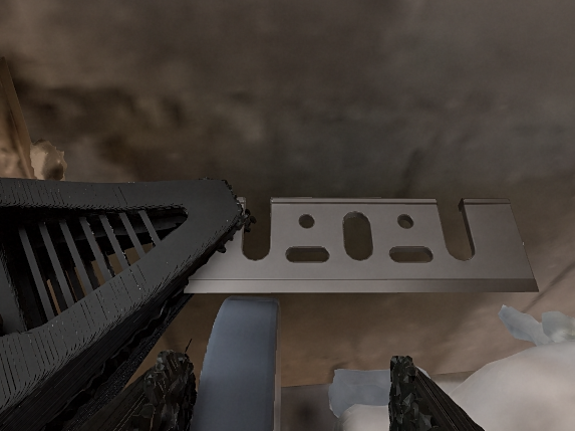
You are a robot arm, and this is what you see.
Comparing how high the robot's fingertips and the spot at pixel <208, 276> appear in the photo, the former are lower.
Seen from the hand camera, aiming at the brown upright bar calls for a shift up.
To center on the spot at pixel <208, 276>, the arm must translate left.
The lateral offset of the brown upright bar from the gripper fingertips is 13 cm to the left.
